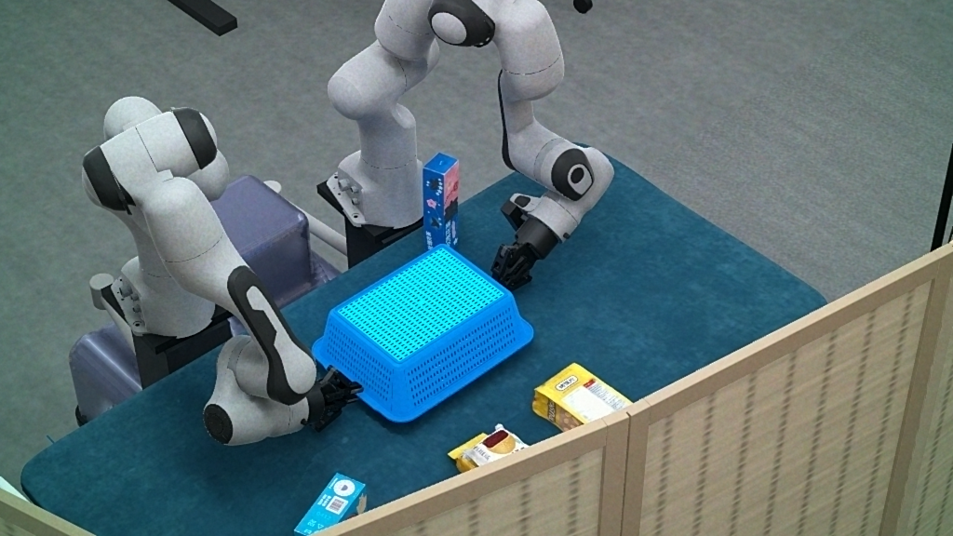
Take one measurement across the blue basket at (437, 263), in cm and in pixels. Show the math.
Real span ≈ 25.2 cm
Edges: (382, 278), (456, 391)
Span in pixels = sqrt((456 - 382)^2 + (391 - 278)^2) = 135 px
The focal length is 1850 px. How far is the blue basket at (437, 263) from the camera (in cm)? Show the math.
Distance from the camera = focal length * real span / span in pixels = 1850 * 25.2 / 135 = 345.3 cm
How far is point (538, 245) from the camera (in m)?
3.483
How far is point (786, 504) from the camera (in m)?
2.416
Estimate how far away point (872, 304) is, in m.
2.234
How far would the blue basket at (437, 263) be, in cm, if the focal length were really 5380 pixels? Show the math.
Distance from the camera = focal length * real span / span in pixels = 5380 * 25.2 / 135 = 1004.3 cm
